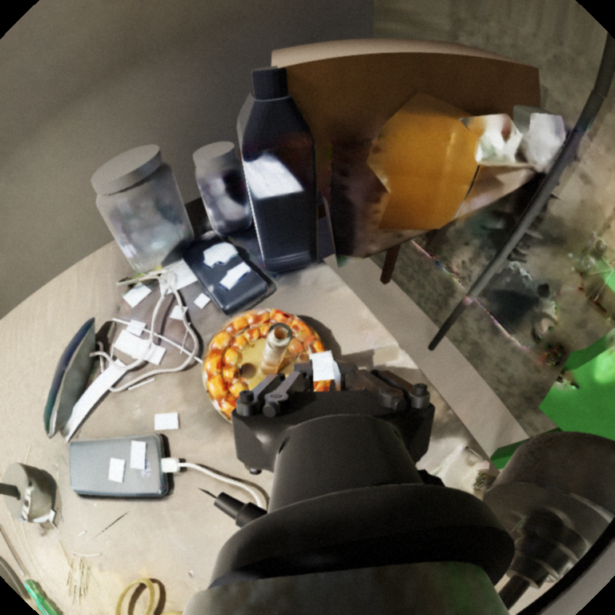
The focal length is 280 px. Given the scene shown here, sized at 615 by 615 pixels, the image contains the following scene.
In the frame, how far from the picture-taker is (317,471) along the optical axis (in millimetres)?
62

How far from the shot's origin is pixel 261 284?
1.139ft

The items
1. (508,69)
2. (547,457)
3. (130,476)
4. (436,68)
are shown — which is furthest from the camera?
(508,69)

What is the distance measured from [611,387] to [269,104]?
0.884 m

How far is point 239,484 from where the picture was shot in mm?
221

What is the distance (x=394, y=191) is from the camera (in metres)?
0.372

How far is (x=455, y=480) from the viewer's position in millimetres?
207

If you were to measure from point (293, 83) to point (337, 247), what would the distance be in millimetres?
256

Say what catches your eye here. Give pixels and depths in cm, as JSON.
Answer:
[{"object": "tall black container", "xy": [274, 173], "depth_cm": 25.6}, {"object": "dark grey power bank", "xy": [97, 450], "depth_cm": 22.8}, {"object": "black plastic case", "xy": [242, 288], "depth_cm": 34.4}, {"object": "grey curved shell", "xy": [83, 343], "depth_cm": 27.9}, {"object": "big dusty jar", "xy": [158, 224], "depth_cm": 32.5}, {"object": "torn white slip", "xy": [219, 250], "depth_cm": 38.3}]

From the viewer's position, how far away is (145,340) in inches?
12.69

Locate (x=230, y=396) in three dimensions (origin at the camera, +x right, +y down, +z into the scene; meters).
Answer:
(-0.071, 0.082, 0.244)

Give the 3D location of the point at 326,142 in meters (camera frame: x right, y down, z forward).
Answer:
(0.021, -0.181, 0.272)

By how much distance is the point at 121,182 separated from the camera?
25.8cm

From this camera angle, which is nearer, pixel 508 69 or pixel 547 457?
pixel 547 457

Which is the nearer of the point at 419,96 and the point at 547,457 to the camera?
the point at 547,457

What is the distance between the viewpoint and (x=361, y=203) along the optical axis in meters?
0.378

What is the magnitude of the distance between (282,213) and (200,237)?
0.568ft

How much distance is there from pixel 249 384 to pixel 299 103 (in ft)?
0.906
